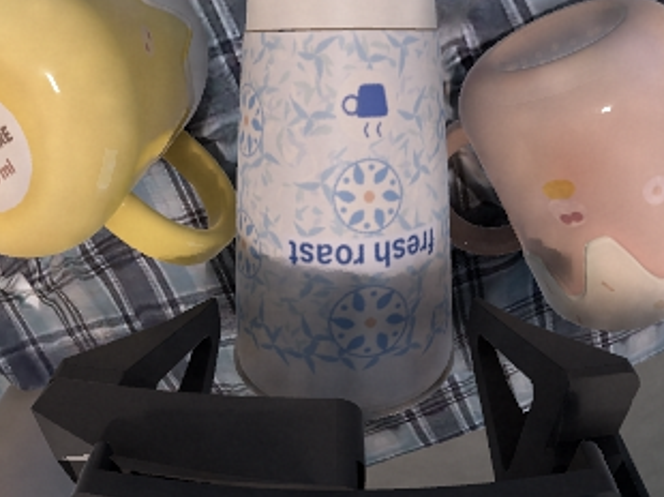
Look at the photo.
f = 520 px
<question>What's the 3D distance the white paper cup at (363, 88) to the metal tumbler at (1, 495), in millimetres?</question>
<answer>249</answer>
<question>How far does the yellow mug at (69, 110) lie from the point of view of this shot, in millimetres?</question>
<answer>108</answer>
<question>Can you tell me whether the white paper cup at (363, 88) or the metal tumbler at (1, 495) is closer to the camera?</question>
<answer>white paper cup</answer>
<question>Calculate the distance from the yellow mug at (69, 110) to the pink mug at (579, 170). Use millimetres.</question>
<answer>133</answer>
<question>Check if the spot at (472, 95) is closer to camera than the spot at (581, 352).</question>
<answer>nope</answer>
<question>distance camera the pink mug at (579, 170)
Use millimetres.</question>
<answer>130</answer>
